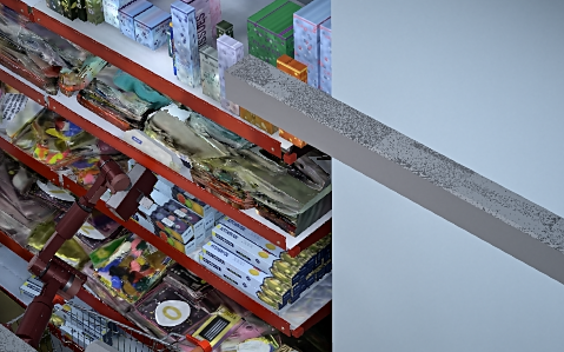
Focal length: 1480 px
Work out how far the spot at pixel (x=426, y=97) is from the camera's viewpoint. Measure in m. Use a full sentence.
The camera is separated from the spot at pixel (x=426, y=97) by 3.26 m.

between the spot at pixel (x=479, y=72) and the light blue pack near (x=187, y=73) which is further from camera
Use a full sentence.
Comparing the light blue pack near (x=187, y=73) and the spot at pixel (x=479, y=72), the more distant object is the light blue pack near (x=187, y=73).

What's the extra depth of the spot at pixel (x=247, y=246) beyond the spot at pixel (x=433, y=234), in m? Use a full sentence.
The spot at pixel (x=247, y=246) is more remote from the camera than the spot at pixel (x=433, y=234) by 0.79 m.

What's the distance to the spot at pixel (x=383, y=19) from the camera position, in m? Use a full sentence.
The spot at pixel (x=383, y=19) is at a depth of 3.23 m.

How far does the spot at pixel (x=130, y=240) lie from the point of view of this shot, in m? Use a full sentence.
In camera coordinates, the spot at pixel (x=130, y=240) has a depth of 4.79 m.

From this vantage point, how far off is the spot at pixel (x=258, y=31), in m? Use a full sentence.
From the look of it, the spot at pixel (x=258, y=31) is 3.96 m from the camera.

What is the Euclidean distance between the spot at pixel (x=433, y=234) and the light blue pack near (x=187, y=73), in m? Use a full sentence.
The segment joining the spot at pixel (x=433, y=234) and the light blue pack near (x=187, y=73) has a length of 0.86 m.

